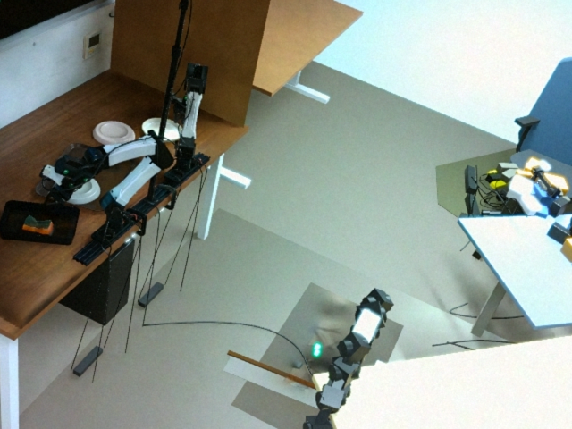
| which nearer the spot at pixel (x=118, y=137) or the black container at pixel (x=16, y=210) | the black container at pixel (x=16, y=210) |
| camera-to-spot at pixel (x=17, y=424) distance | 2.79 metres |
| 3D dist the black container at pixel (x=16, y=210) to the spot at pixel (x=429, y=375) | 1.66 metres |
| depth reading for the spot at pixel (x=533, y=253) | 3.30 metres |
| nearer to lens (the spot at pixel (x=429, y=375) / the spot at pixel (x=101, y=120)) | the spot at pixel (x=429, y=375) |
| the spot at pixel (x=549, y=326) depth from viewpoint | 2.94 metres |
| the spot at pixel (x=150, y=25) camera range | 3.52 metres |
